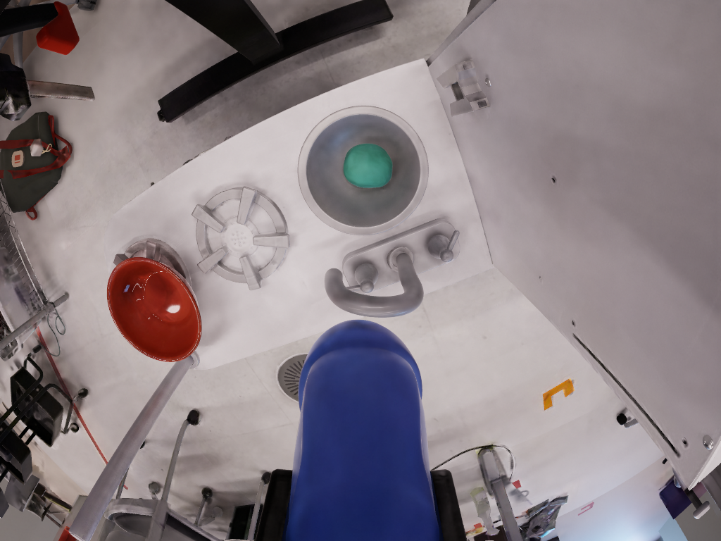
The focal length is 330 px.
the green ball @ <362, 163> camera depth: 40.2 cm
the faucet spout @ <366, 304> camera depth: 28.6 cm
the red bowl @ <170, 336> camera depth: 43.6 cm
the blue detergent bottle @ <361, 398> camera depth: 9.3 cm
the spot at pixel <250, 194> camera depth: 38.3 cm
